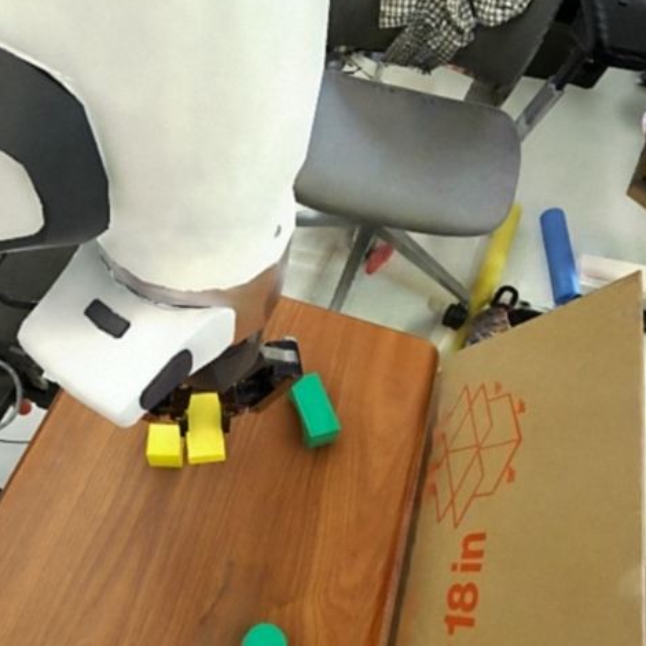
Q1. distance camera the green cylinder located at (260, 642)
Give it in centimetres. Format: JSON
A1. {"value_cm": 33.8}

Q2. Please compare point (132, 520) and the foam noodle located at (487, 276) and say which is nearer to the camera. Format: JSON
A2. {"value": "point (132, 520)"}

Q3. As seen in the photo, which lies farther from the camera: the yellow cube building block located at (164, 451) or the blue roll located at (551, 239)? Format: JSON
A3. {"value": "blue roll"}

